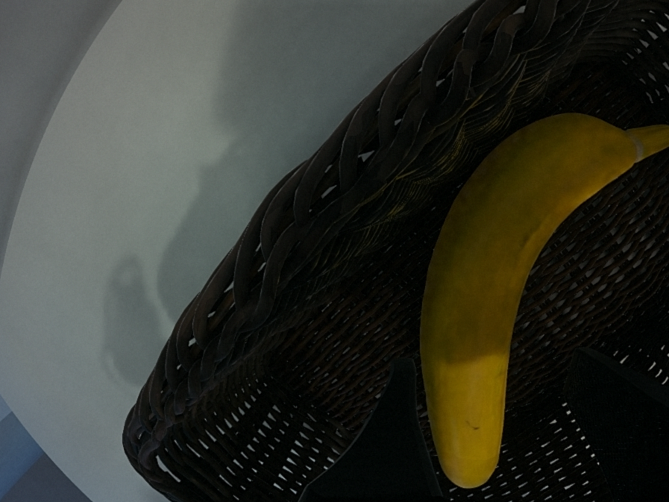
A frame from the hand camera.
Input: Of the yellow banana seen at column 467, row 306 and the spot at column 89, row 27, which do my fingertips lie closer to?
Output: The yellow banana seen at column 467, row 306
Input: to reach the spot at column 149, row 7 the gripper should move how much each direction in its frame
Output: 171 millimetres left / 174 millimetres up / 88 millimetres forward
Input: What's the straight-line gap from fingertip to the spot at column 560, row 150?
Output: ~80 millimetres
